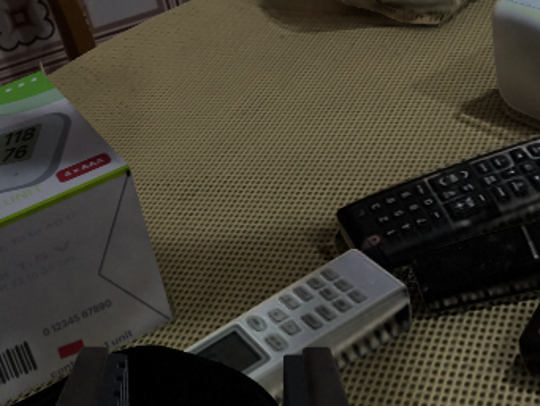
I want the depth gap: how far behind the slim black remote at pixel [539, 254] is the point at [469, 62] in meters? Answer in JSON.

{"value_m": 0.234}

Give the 3D distance separating the slim black remote at pixel [539, 254] and the point at [26, 119]. In meters, please. Answer in JSON.

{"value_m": 0.288}

From where this photo was taken, how far away is the point at [26, 119] in meters? Answer in JSON.

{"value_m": 0.580}

Can you tell if the point at [422, 211] is closer to the camera than the point at [300, 130]? Answer in JSON.

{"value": true}

Please determine how far apart the point at [341, 270] and the point at [300, 130] are. In meters, please. Answer in JSON.

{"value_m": 0.203}

depth from camera for the point at [452, 249]
In meters, please. Answer in JSON.

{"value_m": 0.519}

Depth to the point at [341, 270], please. In meters, please. Answer in JSON.

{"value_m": 0.516}

What distance is there between the point at [469, 62] and the point at [347, 295] in meters? Answer in JSON.

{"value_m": 0.292}

